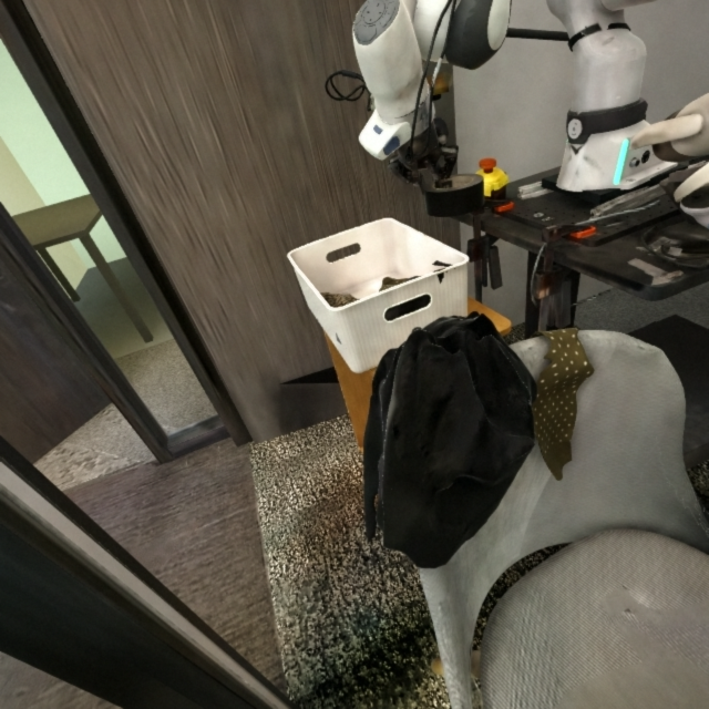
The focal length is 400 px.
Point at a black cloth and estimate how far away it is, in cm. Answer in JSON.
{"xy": [462, 440], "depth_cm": 42.2}
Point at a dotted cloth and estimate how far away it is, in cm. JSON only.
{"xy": [565, 373], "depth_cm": 54.7}
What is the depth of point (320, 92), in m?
1.039
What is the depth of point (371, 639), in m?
1.028
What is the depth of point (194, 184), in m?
1.080
